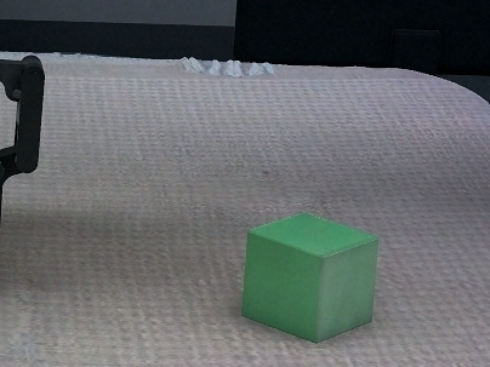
depth from camera for the green cube block seen at 303,264
In inches, please. Tell me briefly.
Depth: 41.4 inches.
how wide the green cube block seen at 303,264 is (inches)? Tell me briefly.
2.8 inches
